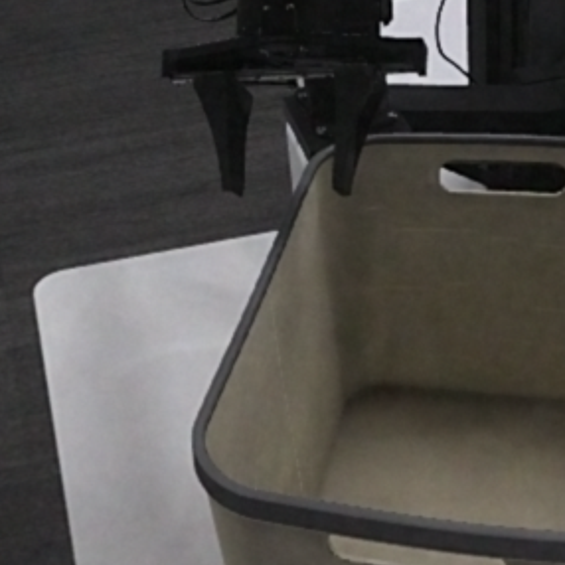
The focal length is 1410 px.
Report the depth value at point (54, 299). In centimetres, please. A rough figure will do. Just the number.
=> 120
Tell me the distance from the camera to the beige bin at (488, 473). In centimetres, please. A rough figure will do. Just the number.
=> 98
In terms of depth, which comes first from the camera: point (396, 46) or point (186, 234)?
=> point (396, 46)
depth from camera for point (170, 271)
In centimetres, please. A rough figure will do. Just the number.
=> 123
